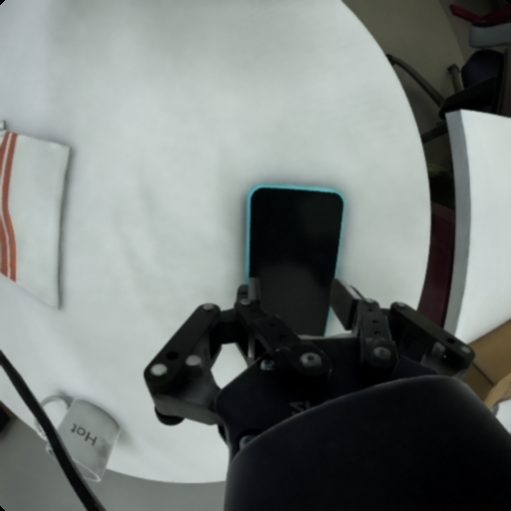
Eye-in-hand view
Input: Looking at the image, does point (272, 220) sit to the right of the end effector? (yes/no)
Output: No.
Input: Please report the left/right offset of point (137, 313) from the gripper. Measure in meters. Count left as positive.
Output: +0.134
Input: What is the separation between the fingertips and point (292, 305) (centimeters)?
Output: 2.2
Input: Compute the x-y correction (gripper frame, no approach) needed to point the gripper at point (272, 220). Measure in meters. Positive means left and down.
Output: (+0.016, -0.048)
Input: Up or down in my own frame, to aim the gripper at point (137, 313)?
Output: down
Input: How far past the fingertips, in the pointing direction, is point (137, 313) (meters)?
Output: 0.021
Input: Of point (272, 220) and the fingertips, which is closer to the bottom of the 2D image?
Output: The fingertips.
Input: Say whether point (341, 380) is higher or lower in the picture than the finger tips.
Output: Lower.
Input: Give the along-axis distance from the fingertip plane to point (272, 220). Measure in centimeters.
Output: 0.9
